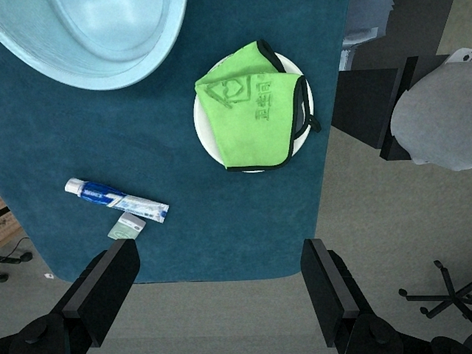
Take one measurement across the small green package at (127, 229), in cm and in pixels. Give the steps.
Actual size: about 5.5 cm
Edge pixels: (117, 222), (137, 236)
Size in the image = sqrt((137 - 117)^2 + (236 - 222)^2) = 24 px
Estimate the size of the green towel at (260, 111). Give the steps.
Actual size: about 20.3 cm
Edge pixels: (237, 50), (282, 166)
Size in the image = sqrt((282 - 237)^2 + (166 - 50)^2) = 124 px
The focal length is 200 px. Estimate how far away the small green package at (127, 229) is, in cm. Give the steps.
Depth = focal length * actual size / size in the image = 200 * 5.5 / 24 = 45.8 cm
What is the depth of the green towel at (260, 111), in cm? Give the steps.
Depth = focal length * actual size / size in the image = 200 * 20.3 / 124 = 32.7 cm
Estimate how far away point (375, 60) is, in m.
0.812
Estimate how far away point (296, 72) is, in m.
0.321
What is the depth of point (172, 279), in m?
0.569
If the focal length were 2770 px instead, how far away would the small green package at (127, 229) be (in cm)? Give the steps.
Depth = focal length * actual size / size in the image = 2770 * 5.5 / 24 = 634.8 cm
